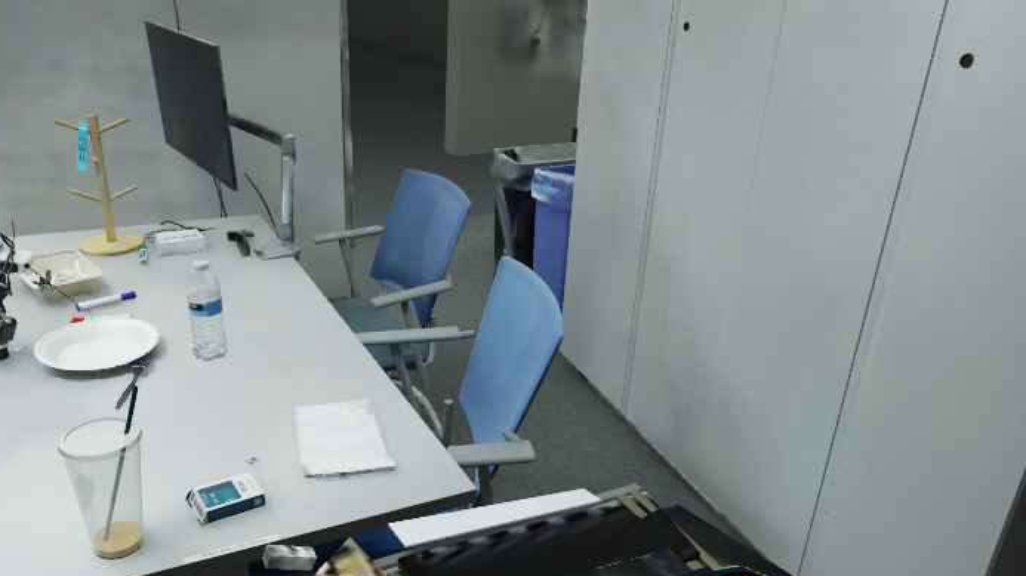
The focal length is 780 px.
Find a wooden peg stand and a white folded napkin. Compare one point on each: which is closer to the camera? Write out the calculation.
Wooden peg stand: at (120, 243), depth ≈ 210.2 cm
White folded napkin: at (323, 430), depth ≈ 131.0 cm
Comparison: 131.0 < 210.2
Closer: white folded napkin
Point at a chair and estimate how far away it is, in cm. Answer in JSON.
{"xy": [487, 387], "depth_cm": 169.9}
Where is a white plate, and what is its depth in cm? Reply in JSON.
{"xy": [117, 341], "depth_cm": 159.4}
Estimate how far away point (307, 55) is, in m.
2.856
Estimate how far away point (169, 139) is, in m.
2.503
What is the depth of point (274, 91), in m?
2.855
